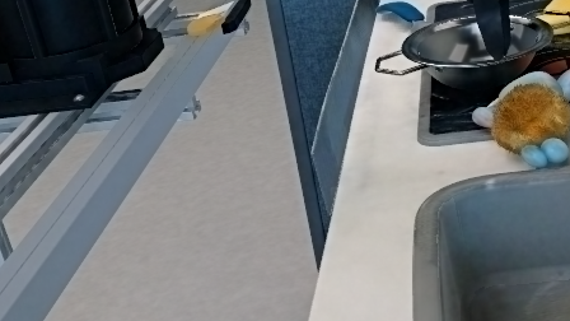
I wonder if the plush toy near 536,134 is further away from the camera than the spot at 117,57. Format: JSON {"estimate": false}
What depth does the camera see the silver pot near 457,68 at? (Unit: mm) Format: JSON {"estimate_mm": 580}
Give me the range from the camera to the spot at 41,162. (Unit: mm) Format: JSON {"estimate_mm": 553}
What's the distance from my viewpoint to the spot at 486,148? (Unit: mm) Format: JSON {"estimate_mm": 549}
